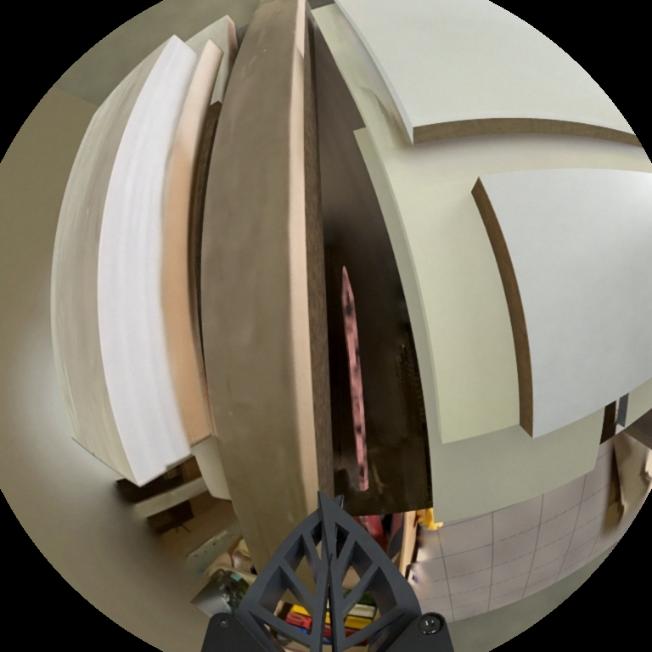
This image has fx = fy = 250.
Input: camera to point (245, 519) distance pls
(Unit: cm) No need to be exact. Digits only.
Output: 12
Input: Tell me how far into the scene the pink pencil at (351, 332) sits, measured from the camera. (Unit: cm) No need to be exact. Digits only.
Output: 14
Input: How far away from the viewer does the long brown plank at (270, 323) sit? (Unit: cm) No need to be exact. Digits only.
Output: 11
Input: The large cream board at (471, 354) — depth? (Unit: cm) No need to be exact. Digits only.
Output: 10
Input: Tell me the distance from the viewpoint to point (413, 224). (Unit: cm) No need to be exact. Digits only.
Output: 11
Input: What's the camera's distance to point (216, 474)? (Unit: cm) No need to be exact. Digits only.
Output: 17
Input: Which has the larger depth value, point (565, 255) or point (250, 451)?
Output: point (250, 451)
